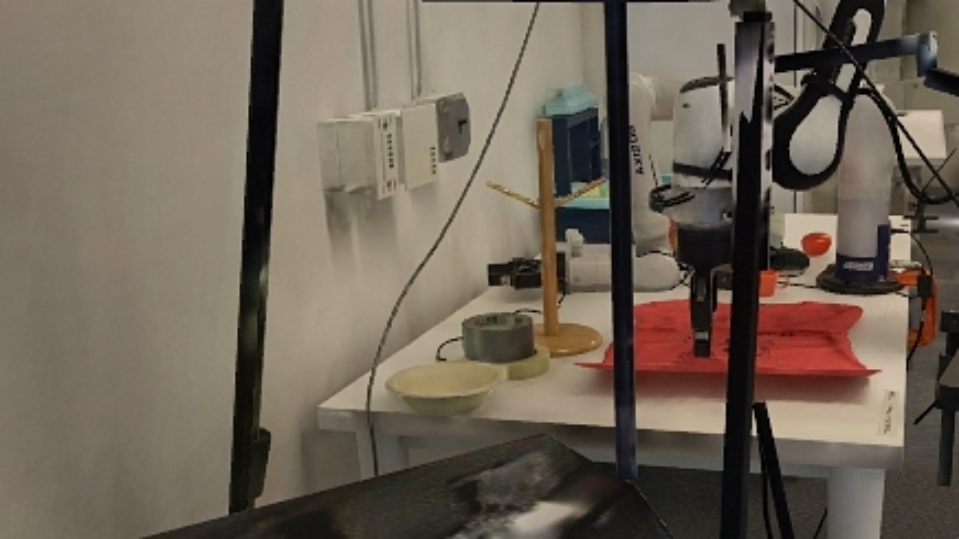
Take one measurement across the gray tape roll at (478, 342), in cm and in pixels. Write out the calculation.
Actual size: about 10.2 cm
Edges: (462, 337), (533, 337)
Apparent size = 533 - 462 = 71 px
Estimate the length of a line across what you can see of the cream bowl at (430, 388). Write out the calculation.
Actual size: about 13.8 cm
Edges: (387, 388), (492, 388)
Apparent size = 492 - 387 = 105 px
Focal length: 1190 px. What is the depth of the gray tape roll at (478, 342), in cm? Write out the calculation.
Distance from the camera = focal length * actual size / apparent size = 1190 * 10.2 / 71 = 171.0 cm
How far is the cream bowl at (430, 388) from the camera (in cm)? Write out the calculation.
Distance from the camera = focal length * actual size / apparent size = 1190 * 13.8 / 105 = 156.4 cm
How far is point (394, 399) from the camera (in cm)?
161.9
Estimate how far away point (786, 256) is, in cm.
228.4
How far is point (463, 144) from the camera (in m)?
1.963
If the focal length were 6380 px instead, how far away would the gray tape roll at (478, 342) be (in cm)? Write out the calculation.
Distance from the camera = focal length * actual size / apparent size = 6380 * 10.2 / 71 = 916.6 cm
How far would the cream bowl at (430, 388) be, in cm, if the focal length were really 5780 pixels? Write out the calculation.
Distance from the camera = focal length * actual size / apparent size = 5780 * 13.8 / 105 = 759.7 cm
